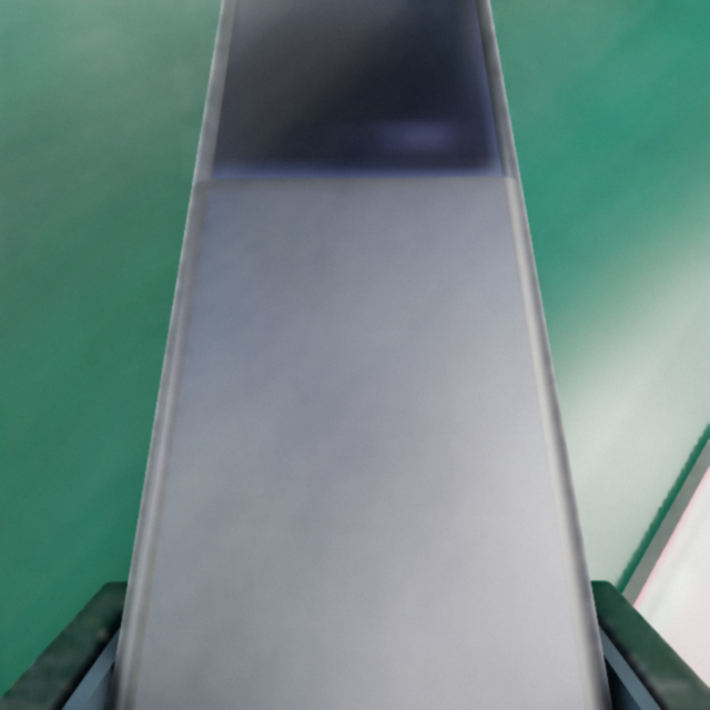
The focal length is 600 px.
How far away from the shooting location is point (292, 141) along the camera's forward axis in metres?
0.098

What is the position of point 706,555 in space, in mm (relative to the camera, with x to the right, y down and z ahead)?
(85, 48, 144)

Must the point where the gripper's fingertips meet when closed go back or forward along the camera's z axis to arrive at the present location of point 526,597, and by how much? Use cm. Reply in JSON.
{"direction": "back", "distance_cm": 1.9}

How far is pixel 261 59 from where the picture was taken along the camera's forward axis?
0.351 ft

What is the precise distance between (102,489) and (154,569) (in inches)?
3.73

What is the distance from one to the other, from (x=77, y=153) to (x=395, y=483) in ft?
0.644

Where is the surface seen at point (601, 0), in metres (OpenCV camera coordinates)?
(0.123, -0.177, 0.298)

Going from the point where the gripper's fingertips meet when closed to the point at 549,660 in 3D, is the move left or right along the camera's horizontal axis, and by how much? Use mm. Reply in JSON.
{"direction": "right", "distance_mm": 20}

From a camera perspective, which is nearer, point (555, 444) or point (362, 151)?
point (555, 444)

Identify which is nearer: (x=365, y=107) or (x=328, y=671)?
(x=328, y=671)

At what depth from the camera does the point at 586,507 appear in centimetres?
16.0

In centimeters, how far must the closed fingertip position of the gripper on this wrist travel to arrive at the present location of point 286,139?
7.9

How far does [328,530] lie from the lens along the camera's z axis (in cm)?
6.9

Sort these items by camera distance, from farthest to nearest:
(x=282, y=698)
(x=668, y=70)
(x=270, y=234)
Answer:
(x=668, y=70), (x=270, y=234), (x=282, y=698)

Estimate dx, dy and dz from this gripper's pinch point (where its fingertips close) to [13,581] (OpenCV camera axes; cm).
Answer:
(-8.0, 1.1, 5.4)

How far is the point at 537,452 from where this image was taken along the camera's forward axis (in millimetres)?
73

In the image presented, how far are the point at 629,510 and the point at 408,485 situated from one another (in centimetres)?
11.4

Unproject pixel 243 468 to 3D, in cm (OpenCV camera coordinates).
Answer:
(-1.4, 1.4, 7.2)

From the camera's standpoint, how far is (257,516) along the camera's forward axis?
0.229ft

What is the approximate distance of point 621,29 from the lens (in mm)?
286

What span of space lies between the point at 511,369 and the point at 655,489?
0.365 feet

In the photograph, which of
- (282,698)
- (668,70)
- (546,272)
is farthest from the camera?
(668,70)

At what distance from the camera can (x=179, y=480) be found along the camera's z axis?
0.072 m

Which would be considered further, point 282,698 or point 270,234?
point 270,234

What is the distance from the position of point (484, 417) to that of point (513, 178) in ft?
0.136

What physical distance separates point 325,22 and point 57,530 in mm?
129

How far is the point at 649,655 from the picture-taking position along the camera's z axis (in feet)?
0.218
